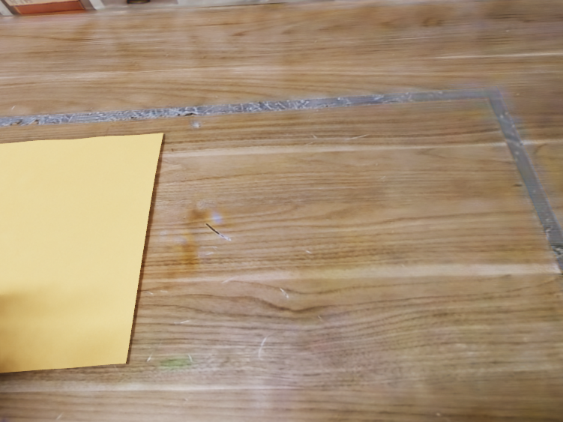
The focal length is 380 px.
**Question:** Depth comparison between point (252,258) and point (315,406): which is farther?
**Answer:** point (252,258)

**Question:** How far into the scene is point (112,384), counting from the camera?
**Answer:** about 36.3cm

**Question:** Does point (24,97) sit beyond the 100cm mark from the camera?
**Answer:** no

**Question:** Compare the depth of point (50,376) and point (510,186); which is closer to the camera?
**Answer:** point (50,376)

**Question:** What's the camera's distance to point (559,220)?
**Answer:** about 42.6cm

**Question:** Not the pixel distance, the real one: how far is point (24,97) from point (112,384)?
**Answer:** about 46.7cm

